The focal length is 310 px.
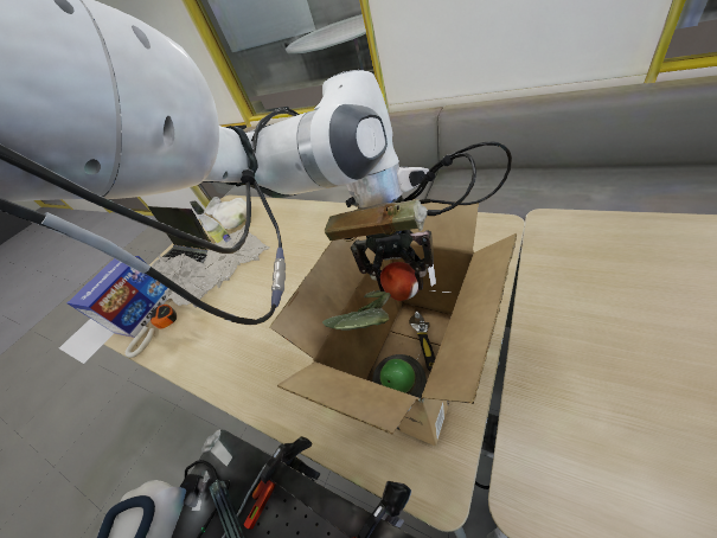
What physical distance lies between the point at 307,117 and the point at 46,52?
0.257m

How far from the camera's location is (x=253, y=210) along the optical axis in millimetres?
1550

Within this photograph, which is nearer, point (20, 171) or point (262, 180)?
point (20, 171)

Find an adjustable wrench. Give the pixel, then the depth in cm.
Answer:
(422, 334), 83.2 cm

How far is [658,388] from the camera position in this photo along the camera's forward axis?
63.5 centimetres

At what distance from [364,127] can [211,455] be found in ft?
2.447

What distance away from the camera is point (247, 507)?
1.965 ft

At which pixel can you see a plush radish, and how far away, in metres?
(402, 286), 0.531 metres

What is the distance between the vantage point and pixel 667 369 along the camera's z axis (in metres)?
0.652

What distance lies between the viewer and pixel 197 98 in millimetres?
192

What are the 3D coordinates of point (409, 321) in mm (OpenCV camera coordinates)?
(141, 146, 870)

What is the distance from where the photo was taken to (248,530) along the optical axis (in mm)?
575

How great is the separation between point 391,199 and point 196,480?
684 mm

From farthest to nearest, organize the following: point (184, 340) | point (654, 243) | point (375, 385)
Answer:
point (184, 340), point (654, 243), point (375, 385)

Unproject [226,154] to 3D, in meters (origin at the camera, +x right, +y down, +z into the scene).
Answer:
(-0.146, -0.127, 0.343)

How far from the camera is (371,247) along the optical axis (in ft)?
1.779

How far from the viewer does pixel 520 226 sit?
3.346ft

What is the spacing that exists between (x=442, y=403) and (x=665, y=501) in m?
0.380
